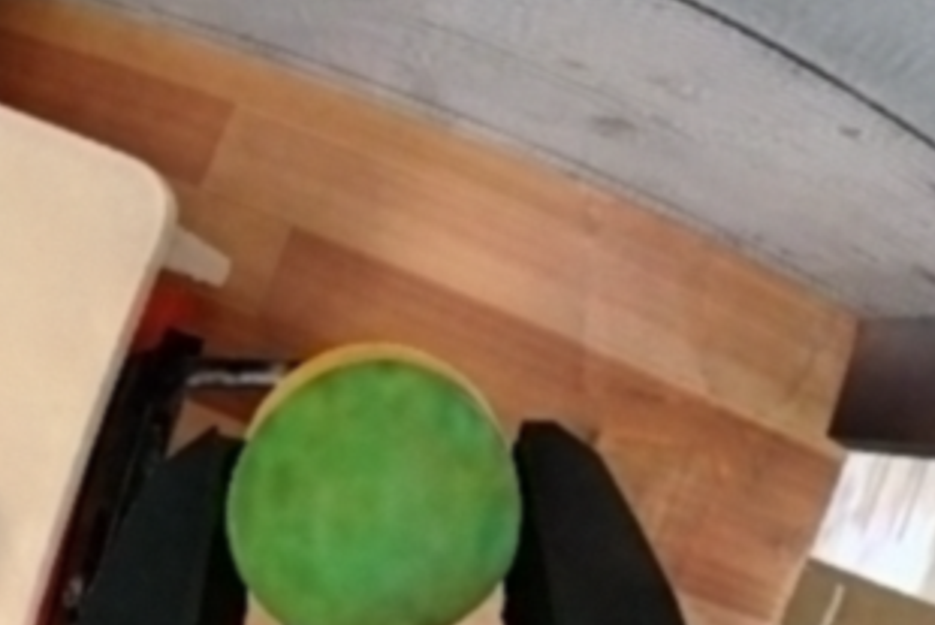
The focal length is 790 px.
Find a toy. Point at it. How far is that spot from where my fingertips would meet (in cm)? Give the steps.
Where the fingertips would meet: pixel (374, 473), depth ≈ 10.9 cm
Toy: pixel (360, 563), depth ≈ 7.7 cm
Forward = object depth − fingertip depth = 7.7 − 10.9 = -3.2 cm
Right of the fingertips ≈ -0.1 cm
Down from the fingertips ≈ 0.5 cm
Distance = √(forward² + right² + down²) = √((-3.2)² + (-0.1)² + 0.5²) = 3.2 cm
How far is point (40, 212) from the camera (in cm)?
13.5
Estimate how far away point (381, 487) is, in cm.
7.7
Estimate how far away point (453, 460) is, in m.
0.079
